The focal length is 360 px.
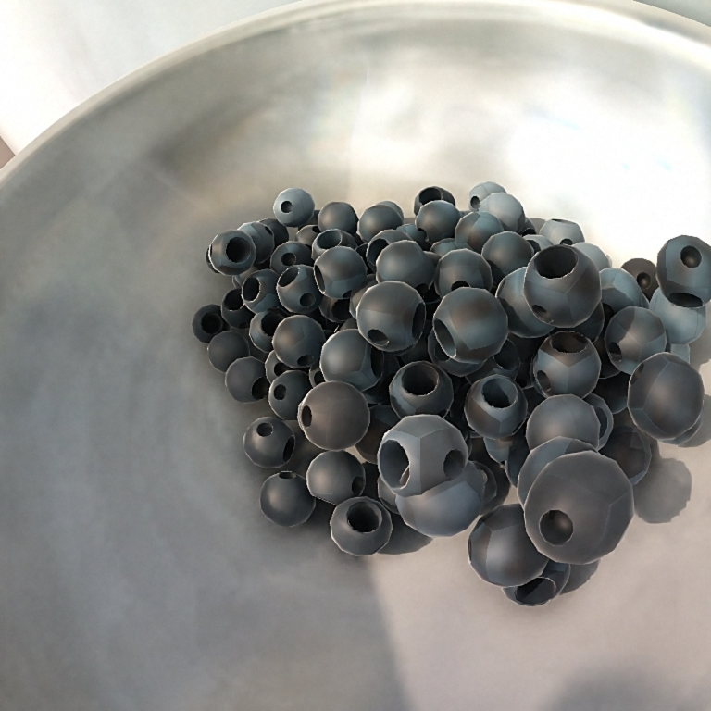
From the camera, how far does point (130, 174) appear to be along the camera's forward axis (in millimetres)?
151

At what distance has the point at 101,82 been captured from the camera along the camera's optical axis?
0.36 metres

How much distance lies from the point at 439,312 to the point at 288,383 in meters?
0.06

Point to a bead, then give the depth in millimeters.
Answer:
(321,416), 82 millimeters

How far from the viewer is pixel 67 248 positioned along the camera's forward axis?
5.25 inches

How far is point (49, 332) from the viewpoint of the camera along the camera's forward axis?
0.12 metres

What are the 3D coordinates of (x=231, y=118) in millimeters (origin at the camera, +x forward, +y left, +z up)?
(167, 71, 136)

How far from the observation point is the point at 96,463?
110mm

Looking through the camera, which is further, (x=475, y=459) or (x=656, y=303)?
(x=475, y=459)

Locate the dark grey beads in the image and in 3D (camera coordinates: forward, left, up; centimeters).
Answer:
[397, 343], at (8.5, -1.0, 0.3)

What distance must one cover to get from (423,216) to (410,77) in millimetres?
110

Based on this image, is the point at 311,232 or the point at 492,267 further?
the point at 311,232

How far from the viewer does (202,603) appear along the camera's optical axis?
84mm

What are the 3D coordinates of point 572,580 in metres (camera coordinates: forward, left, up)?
(0.069, -0.057, -0.059)

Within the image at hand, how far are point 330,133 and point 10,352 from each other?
19.8 cm

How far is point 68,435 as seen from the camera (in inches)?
4.32

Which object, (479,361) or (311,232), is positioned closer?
(479,361)

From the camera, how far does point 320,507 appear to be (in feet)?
0.36

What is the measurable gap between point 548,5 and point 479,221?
4.58 inches
